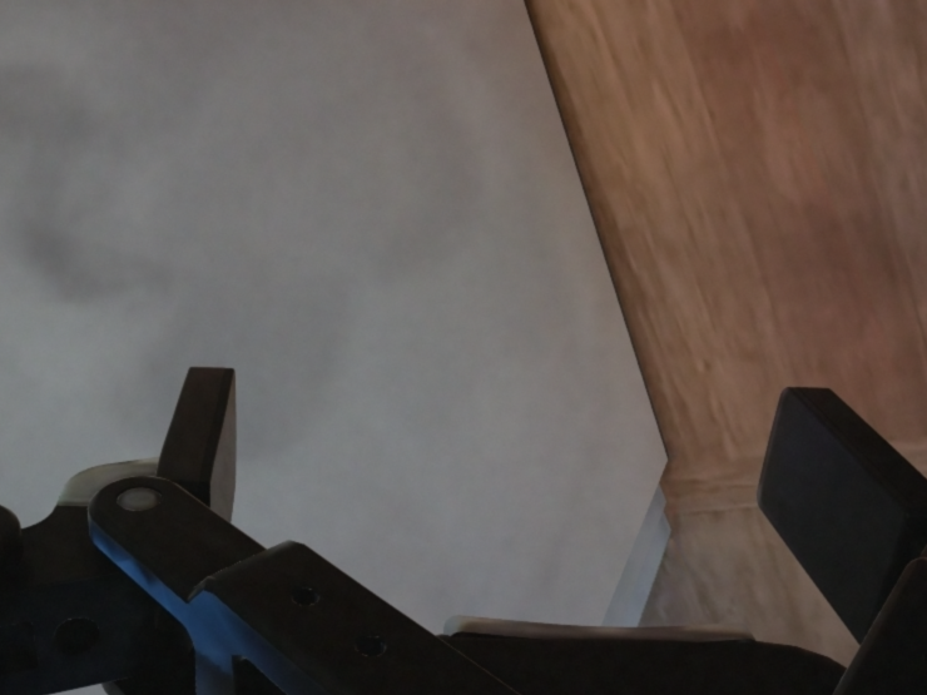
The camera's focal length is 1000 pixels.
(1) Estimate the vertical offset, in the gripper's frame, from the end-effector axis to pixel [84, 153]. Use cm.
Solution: down: 4.3
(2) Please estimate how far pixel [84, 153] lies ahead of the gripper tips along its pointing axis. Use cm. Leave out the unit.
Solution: 40.7
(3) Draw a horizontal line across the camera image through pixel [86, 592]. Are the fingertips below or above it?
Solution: above
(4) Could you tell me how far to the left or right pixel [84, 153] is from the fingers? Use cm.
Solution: left: 16.5
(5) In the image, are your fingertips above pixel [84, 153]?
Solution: no
